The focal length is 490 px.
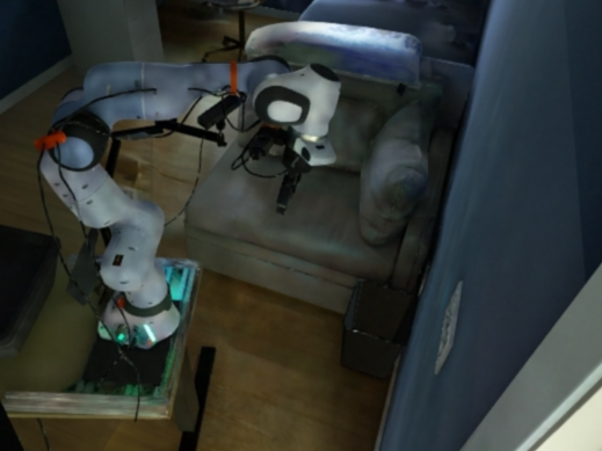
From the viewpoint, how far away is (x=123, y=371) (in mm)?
1307

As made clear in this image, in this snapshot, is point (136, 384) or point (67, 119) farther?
point (136, 384)

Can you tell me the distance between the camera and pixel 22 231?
143.0 centimetres

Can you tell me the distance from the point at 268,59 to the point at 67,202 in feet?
1.715

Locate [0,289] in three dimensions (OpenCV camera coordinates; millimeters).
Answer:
(-819, 173, 1317)

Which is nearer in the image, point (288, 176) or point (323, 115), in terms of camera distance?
point (323, 115)

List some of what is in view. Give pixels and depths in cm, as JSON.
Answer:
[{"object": "wall light switch", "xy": [454, 307], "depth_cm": 99.1}, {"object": "grey sofa pillow", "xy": [386, 201], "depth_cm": 199.0}, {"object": "bin", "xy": [378, 317], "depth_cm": 223.7}]

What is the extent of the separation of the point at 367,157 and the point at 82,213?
151.1cm

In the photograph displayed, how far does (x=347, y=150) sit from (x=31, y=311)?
1.566 meters

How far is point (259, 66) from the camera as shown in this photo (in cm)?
102.4

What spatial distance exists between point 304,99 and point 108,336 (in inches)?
34.65

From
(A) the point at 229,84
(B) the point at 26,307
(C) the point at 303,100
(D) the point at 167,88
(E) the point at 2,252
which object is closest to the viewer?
(D) the point at 167,88

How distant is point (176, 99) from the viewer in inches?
36.37

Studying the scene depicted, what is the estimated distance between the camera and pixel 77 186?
99.6 centimetres

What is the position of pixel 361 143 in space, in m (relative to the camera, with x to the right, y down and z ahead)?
(0.297, -0.407, 2.402)

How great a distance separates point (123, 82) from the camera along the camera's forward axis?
34.93 inches

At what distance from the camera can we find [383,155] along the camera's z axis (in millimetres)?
2223

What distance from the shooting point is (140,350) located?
1352 mm
